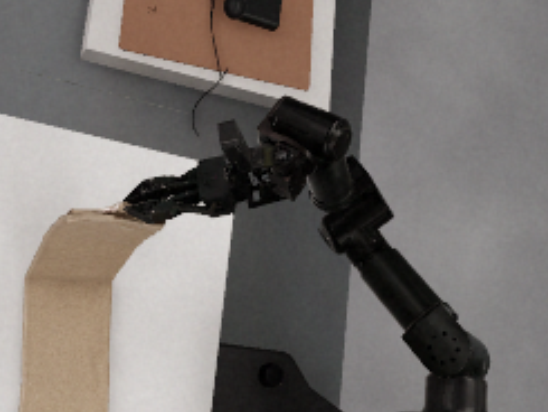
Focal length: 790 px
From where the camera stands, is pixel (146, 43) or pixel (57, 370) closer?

pixel (57, 370)

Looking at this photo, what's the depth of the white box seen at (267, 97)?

Estimated at 270 cm.

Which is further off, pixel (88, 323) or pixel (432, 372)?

Looks like pixel (88, 323).

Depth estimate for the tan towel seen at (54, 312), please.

I'd estimate 156 cm.

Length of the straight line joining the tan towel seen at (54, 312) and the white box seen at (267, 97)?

Looks like 135 cm.

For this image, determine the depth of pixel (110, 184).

It's 168 cm away.

